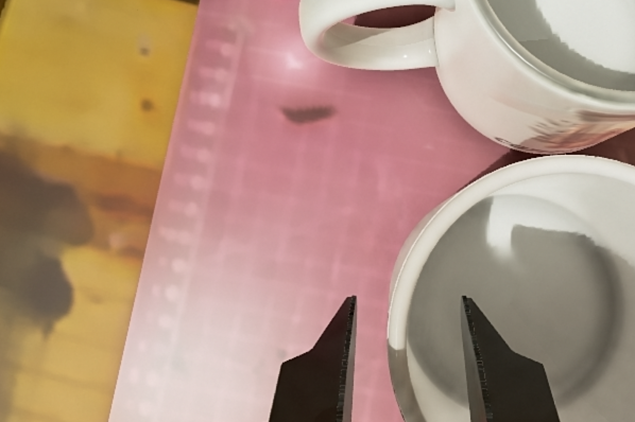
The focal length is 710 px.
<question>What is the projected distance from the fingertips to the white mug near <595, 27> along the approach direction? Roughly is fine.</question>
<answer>Approximately 4 inches.</answer>
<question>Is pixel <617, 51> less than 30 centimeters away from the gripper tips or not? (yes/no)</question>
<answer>Yes.</answer>
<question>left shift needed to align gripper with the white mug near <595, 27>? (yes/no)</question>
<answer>No.</answer>
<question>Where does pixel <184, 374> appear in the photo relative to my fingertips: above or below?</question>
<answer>Below.</answer>
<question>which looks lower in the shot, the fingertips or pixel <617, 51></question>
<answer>The fingertips.</answer>
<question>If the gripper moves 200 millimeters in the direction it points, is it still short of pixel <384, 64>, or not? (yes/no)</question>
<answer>No.</answer>
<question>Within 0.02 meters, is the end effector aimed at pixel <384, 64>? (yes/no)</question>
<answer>No.</answer>
